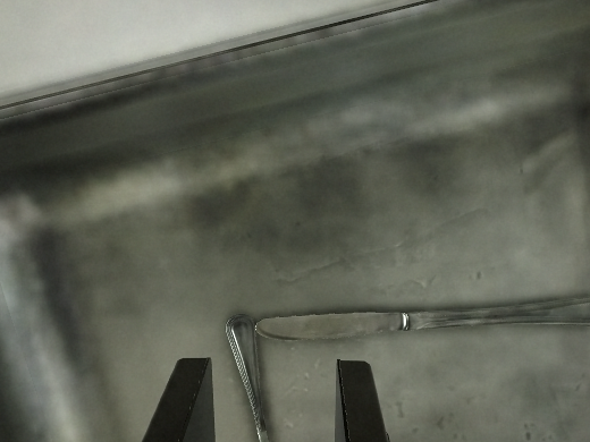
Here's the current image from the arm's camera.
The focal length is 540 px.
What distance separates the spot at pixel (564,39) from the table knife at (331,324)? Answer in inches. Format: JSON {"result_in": 8.3}
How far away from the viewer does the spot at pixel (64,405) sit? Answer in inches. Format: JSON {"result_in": 12.9}
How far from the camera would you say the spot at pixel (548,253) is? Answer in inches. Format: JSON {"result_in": 13.5}
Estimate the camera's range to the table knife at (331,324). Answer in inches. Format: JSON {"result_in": 13.3}
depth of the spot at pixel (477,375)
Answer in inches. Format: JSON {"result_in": 13.8}
